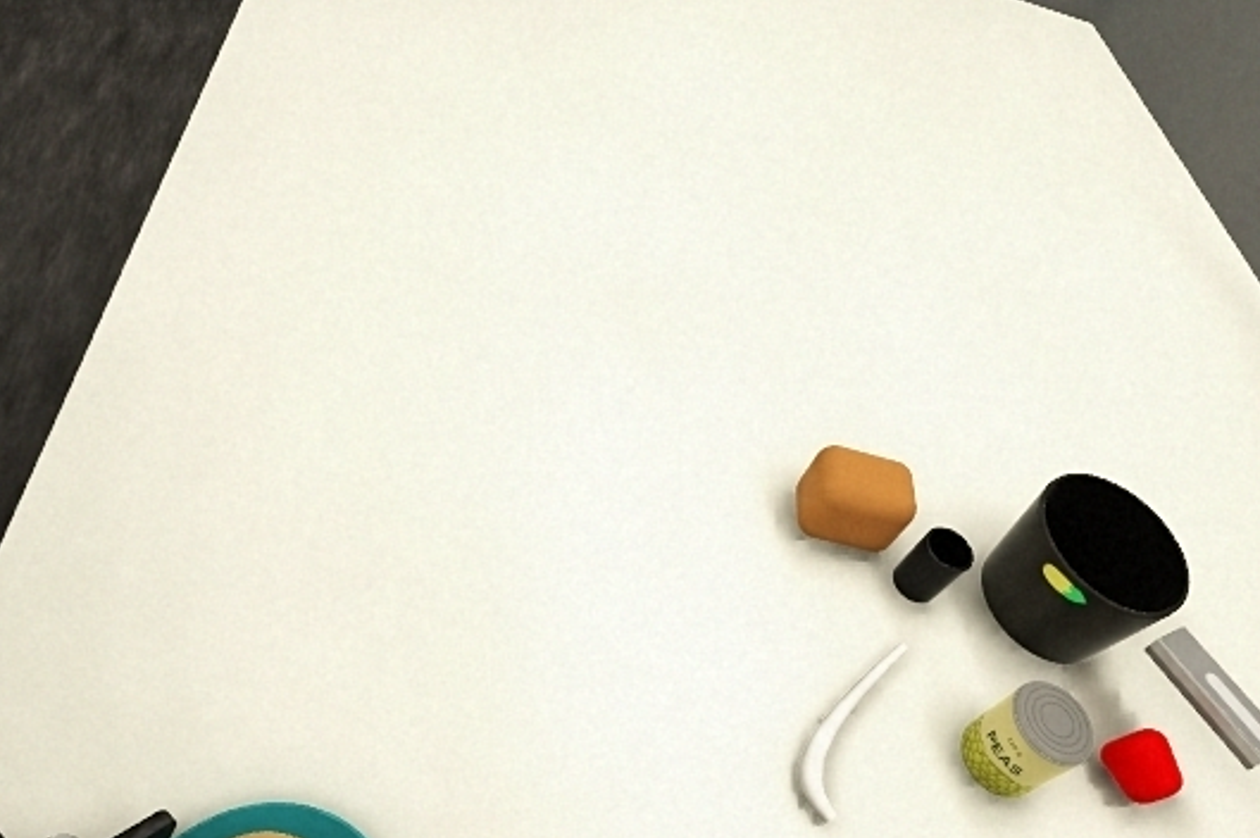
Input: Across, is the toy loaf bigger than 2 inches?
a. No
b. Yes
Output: b
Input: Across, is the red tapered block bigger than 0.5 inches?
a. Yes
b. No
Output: a
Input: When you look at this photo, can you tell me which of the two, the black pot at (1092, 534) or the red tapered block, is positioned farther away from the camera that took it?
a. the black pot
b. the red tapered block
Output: a
